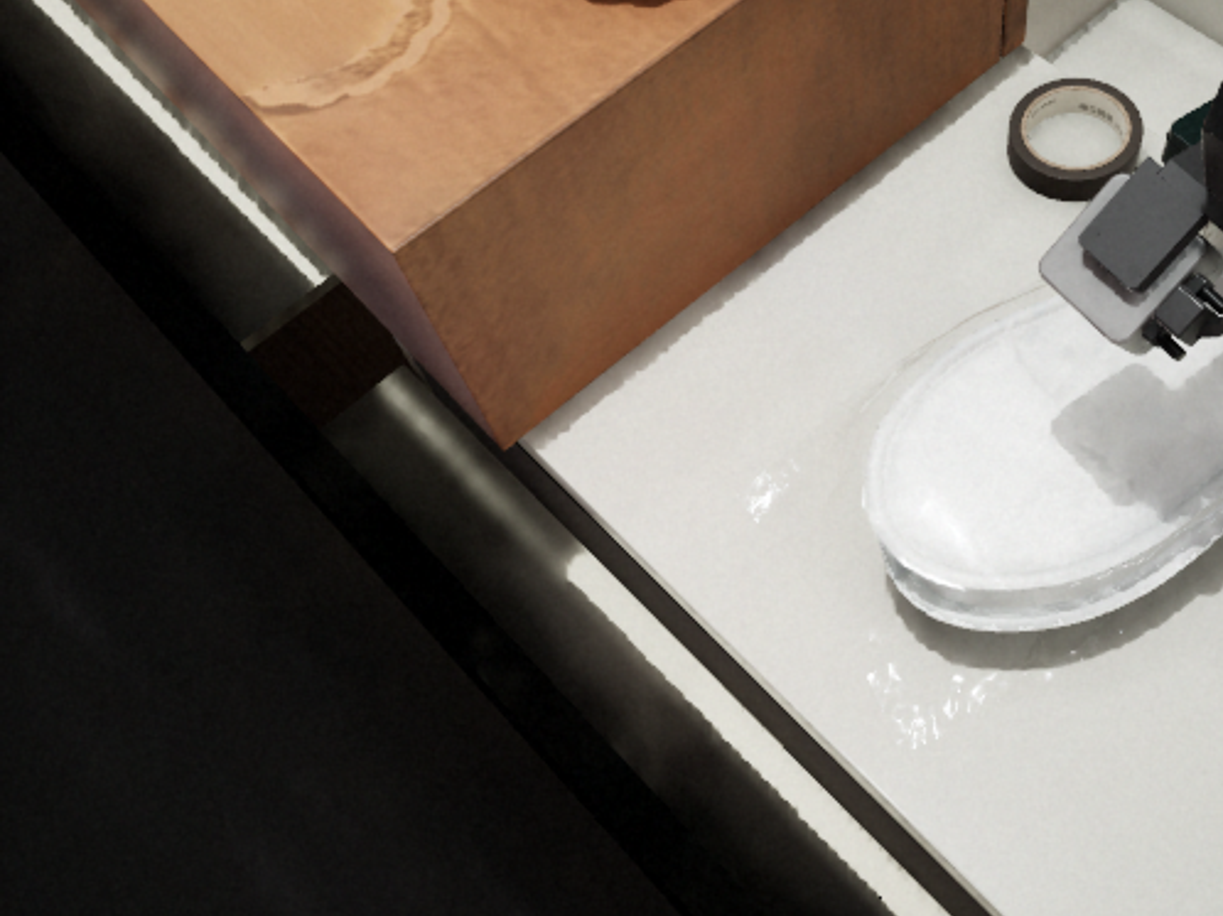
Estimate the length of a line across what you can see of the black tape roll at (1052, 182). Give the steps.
True size ≈ 6.2 cm
Edge pixels: (1006, 139), (1141, 139)
Size in pixels = 1141 − 1006 = 135 px
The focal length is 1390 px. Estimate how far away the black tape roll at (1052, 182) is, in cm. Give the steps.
Depth = focal length × true size ÷ size in pixels = 1390 × 6.2 ÷ 135 = 63.8 cm
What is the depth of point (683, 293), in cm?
63.6
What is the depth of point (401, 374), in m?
0.75
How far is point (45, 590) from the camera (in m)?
1.32
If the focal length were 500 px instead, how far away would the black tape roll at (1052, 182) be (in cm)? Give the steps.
Depth = focal length × true size ÷ size in pixels = 500 × 6.2 ÷ 135 = 23.0 cm
